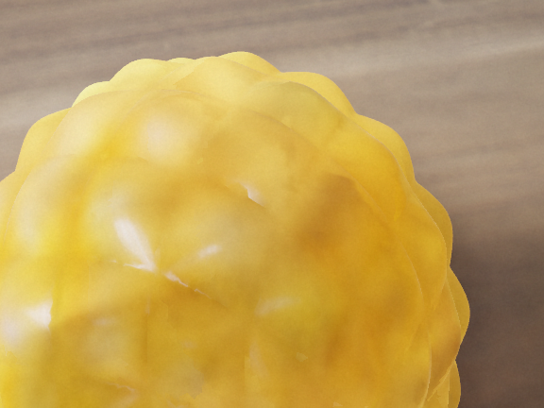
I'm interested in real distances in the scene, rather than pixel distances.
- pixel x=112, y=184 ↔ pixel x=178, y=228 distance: 1cm
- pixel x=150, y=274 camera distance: 10cm
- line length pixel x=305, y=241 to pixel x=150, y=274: 2cm
